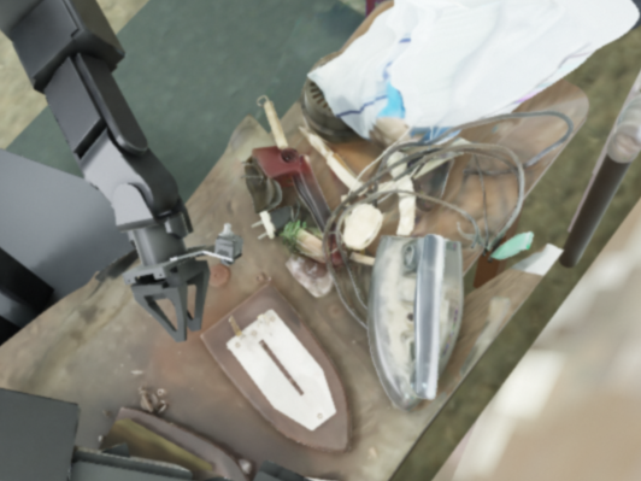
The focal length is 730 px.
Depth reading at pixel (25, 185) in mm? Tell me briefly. About 1478 mm from the camera.
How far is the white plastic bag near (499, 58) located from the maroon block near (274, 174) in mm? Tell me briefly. Roughly 332 mm in a straight line.
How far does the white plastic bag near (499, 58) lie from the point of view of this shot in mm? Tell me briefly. Roughly 981 mm.
